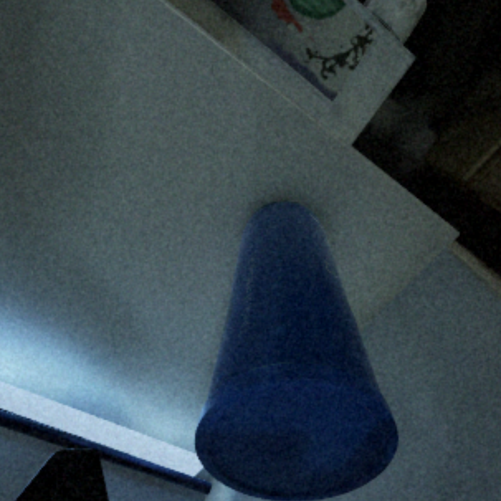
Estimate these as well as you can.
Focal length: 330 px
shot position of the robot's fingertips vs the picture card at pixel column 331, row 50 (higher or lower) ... lower
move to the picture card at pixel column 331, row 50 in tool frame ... 5.5 cm to the right, 20.4 cm up and 36.1 cm forward
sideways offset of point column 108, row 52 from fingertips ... 12.3 cm to the left
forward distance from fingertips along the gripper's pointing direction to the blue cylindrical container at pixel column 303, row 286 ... 8.7 cm
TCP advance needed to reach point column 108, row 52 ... 20.2 cm
